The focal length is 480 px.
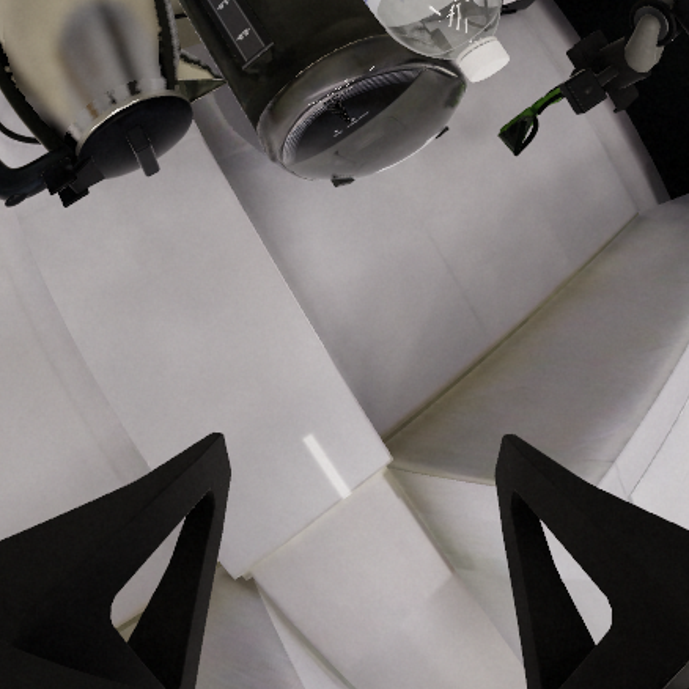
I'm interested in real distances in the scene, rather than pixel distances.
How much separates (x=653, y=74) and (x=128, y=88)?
1.063 meters

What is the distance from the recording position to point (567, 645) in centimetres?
7.9

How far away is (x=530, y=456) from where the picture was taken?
9.4cm

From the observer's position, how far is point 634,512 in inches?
2.54

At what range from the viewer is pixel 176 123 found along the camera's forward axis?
11.96 inches

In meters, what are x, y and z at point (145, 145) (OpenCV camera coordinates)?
(-0.135, -0.130, 0.280)

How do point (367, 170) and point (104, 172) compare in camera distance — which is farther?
point (367, 170)

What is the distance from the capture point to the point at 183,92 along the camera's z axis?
0.970ft

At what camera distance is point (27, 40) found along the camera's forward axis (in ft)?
0.750

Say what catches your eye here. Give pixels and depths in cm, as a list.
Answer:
- white bottle cap (488, 55): 25.1 cm
- silver electric kettle (117, 38): 24.3 cm

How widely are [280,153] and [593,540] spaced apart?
363mm

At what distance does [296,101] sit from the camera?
1.012 ft

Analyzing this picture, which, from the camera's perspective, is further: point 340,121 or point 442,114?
point 442,114

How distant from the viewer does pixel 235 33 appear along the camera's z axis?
36.8 centimetres

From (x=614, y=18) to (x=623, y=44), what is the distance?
588 millimetres

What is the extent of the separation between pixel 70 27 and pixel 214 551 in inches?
12.66

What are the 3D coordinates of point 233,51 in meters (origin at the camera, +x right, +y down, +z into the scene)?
(-0.106, -0.269, 0.374)

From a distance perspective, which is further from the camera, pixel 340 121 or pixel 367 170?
pixel 367 170
